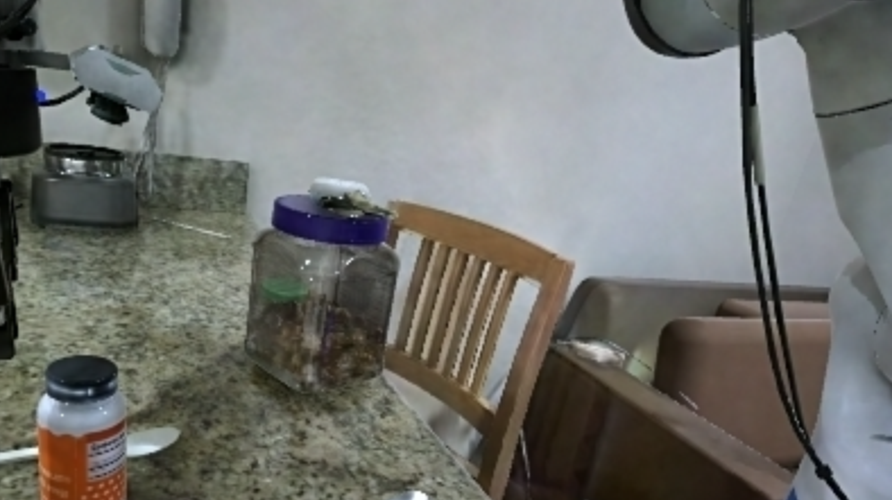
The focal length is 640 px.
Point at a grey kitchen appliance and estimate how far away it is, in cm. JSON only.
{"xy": [75, 182], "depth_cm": 100.5}
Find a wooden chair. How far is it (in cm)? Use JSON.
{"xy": [551, 299], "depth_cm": 107.9}
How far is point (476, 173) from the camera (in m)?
1.532
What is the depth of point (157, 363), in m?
0.647
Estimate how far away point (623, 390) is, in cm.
150.1
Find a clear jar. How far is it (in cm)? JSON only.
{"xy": [304, 326], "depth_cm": 60.1}
